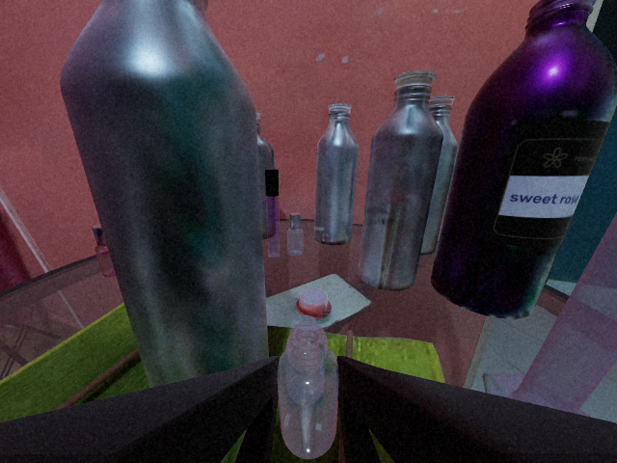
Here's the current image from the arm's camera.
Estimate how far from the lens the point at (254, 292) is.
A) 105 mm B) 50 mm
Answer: A)
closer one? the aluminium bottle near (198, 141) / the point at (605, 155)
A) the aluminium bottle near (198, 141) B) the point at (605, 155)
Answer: A)
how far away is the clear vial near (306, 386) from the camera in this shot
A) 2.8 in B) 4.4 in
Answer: A)
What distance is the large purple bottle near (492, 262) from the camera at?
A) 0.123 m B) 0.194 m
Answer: B)
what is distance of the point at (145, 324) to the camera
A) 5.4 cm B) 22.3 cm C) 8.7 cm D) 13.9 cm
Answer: C)
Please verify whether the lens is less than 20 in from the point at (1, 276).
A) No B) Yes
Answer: A)
